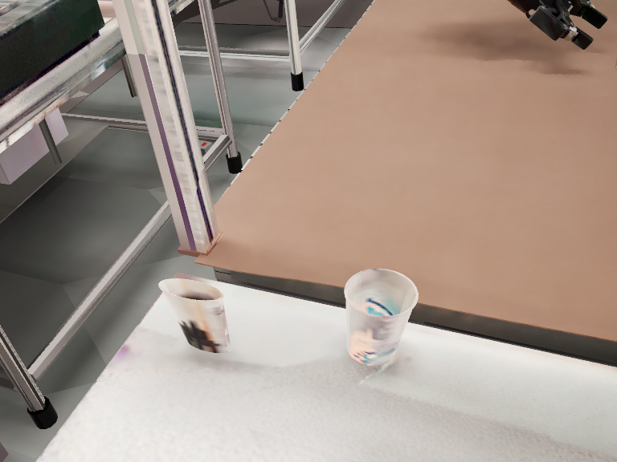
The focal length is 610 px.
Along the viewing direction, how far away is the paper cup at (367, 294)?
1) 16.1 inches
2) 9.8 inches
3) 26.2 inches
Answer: 3
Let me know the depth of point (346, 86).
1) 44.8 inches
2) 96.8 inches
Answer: 1
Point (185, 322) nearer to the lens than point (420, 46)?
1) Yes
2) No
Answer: 1
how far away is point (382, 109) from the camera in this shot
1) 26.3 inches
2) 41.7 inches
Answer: 2
